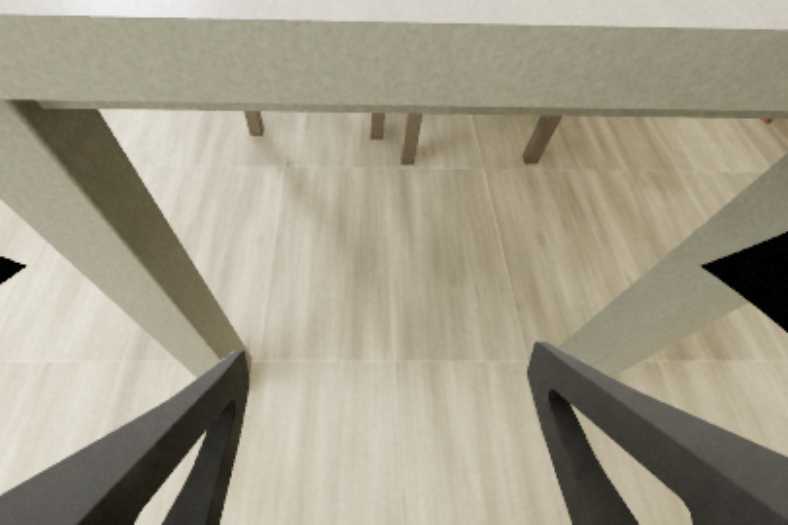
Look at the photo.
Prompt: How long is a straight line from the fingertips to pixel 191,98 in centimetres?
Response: 16.1

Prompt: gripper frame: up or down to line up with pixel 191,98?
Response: up

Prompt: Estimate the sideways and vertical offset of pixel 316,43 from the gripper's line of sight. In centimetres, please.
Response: left by 2.8, then up by 8.6

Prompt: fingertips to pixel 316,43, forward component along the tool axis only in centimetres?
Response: 10.5

